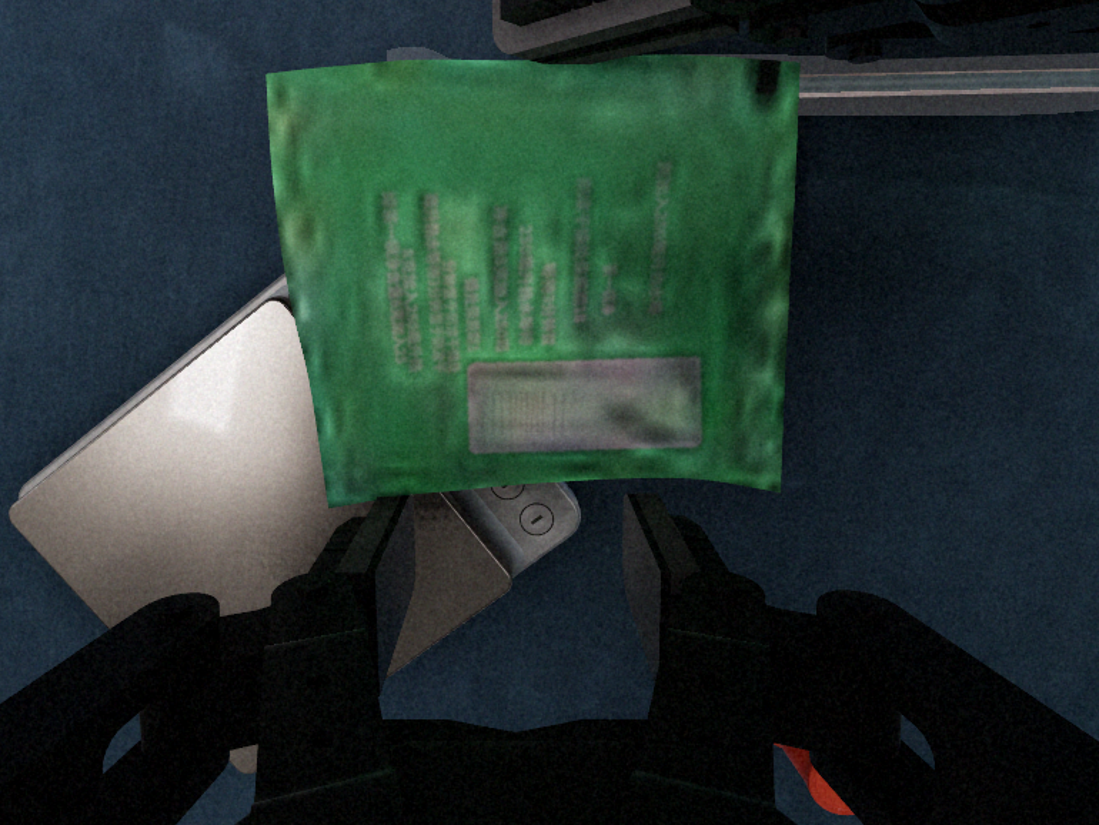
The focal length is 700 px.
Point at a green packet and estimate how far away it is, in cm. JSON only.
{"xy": [625, 253], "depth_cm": 13.2}
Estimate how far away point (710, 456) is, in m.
0.146
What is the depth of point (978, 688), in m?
0.082
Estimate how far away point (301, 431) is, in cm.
17.9
